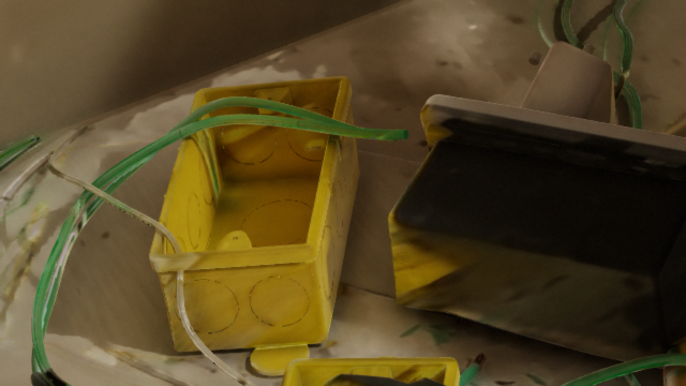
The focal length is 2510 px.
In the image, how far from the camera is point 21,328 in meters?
0.927

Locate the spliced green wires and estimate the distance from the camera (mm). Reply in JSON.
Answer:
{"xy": [366, 133], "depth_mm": 897}

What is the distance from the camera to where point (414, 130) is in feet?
3.222

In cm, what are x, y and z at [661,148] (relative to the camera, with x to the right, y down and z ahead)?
(10.5, -1.5, 82.4)

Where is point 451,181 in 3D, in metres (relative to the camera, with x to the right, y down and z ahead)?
(0.037, -0.004, 0.856)

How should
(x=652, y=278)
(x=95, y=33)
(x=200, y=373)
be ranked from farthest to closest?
(x=95, y=33) → (x=200, y=373) → (x=652, y=278)

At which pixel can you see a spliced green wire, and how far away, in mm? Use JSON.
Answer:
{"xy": [244, 101], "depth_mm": 922}

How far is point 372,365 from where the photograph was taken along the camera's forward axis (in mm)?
812

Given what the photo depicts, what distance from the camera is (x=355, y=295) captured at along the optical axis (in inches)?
35.84

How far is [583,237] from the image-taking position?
825 mm

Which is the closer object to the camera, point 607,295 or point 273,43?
point 607,295

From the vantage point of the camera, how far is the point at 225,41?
1031mm

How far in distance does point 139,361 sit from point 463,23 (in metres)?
0.222

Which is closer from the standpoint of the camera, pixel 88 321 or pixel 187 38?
pixel 88 321

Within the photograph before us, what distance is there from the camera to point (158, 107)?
102.2 cm

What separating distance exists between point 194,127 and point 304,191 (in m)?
0.062

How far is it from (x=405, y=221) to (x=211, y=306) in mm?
79

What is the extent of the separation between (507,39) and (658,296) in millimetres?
227

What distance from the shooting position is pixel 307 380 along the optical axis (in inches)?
32.31
